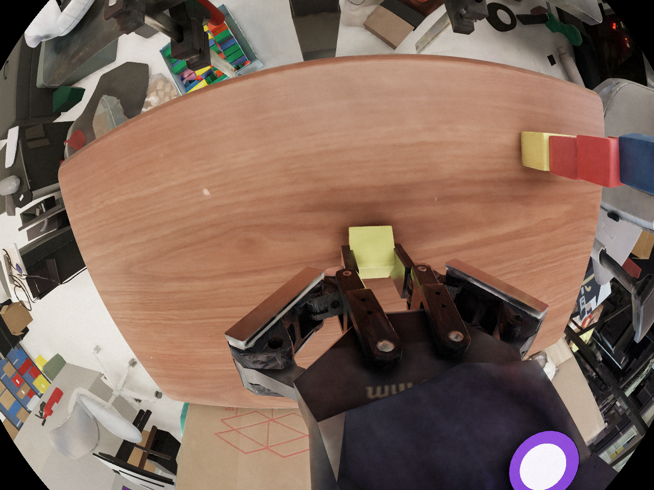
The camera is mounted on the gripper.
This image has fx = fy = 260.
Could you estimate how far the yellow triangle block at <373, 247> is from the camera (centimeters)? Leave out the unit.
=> 16.1
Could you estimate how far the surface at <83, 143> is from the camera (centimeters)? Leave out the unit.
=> 53.7
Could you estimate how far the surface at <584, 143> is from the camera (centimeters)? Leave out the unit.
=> 9.0
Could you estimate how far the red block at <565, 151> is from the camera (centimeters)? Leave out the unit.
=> 11.0
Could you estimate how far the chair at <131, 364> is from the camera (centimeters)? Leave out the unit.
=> 126.4
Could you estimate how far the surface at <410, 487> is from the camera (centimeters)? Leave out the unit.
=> 2.8
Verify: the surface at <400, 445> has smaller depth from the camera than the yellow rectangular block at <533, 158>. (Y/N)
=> Y.
